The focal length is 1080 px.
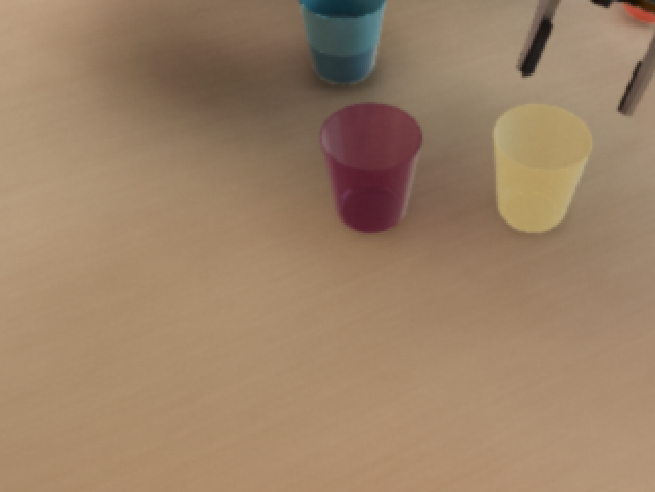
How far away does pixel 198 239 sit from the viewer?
2.835 feet

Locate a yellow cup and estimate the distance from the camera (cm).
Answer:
(551,141), 85.8 cm

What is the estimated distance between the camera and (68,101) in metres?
0.98

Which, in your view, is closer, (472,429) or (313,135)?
(472,429)

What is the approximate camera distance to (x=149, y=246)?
2.826 ft

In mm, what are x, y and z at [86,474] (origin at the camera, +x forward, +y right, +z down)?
(732, -151, 146)

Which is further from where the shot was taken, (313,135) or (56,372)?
(313,135)

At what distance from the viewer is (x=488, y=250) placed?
0.85 metres

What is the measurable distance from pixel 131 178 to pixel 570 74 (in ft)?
1.33

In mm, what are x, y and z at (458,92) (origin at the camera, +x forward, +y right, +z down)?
(976, 119, -140)

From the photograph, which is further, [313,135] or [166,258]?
[313,135]

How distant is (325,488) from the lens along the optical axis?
71.7cm

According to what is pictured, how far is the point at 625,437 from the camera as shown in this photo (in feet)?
2.40

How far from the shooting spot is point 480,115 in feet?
3.13

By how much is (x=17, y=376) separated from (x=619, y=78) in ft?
1.90

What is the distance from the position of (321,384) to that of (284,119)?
280 mm

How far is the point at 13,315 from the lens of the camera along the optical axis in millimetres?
821

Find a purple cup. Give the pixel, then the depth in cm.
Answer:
(380, 192), 81.4 cm

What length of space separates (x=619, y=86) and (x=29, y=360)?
0.56 meters
